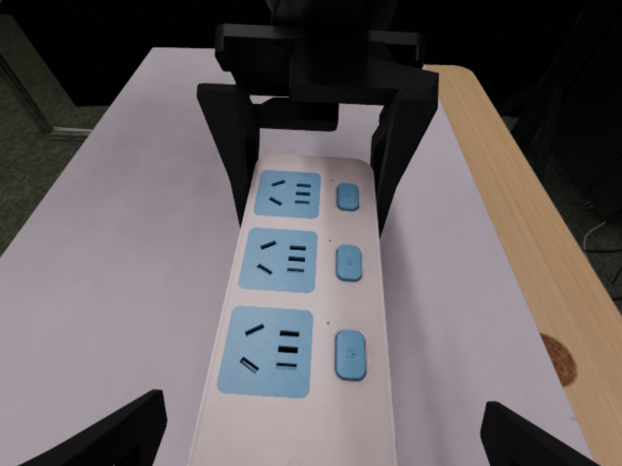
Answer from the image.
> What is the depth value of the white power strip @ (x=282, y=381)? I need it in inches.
4.6 inches.
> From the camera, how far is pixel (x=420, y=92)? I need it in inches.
Roughly 5.9 inches.
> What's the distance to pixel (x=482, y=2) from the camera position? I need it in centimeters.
Estimated at 122.0 centimeters.
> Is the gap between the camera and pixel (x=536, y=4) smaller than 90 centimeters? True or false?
false
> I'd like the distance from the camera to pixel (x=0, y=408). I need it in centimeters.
Around 22.9 centimeters.
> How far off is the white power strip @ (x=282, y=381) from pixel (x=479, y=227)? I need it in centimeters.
30.2 centimeters or so.
